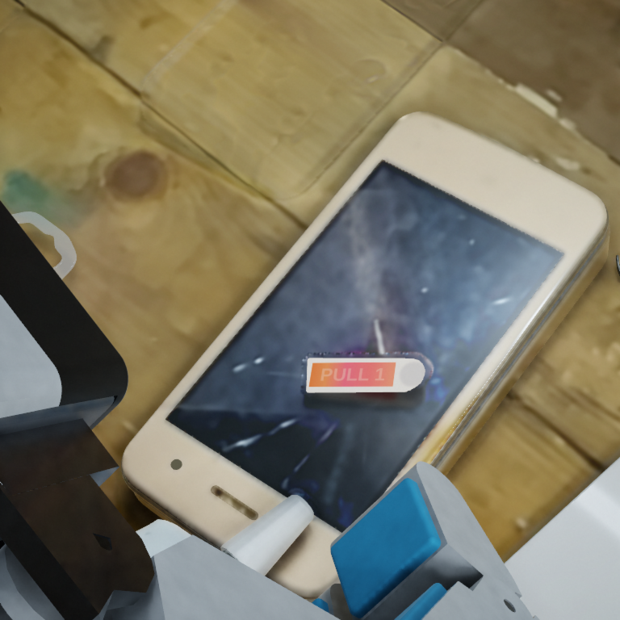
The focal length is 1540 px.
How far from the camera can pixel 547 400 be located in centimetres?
39.6

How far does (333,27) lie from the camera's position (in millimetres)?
470

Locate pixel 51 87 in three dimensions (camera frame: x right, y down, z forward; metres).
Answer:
(-0.078, -0.067, 0.468)

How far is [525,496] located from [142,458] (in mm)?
96

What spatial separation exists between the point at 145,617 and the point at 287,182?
0.263 meters

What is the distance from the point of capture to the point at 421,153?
0.419 meters

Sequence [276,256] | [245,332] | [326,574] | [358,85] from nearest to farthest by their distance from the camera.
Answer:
[326,574], [245,332], [276,256], [358,85]

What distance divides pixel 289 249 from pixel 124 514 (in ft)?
0.291

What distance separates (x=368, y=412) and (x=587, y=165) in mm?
105

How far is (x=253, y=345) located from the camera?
1.297 feet

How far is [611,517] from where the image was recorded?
365 mm

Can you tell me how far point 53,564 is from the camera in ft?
0.582

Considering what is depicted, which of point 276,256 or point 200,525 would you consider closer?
point 200,525

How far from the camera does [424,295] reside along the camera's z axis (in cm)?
39.6

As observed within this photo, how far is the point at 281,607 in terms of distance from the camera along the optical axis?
0.686 feet

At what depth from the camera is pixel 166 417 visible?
0.388 m

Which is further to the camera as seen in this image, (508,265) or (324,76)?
(324,76)

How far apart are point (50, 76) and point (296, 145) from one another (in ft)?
0.270

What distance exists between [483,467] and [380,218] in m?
0.072

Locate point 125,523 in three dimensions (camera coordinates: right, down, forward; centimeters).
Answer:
(-2.3, 2.7, 19.5)

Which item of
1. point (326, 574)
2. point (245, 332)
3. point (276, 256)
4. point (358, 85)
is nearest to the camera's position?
point (326, 574)

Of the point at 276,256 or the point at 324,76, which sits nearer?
the point at 276,256

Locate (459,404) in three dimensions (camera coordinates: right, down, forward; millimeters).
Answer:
(37, 23, 380)
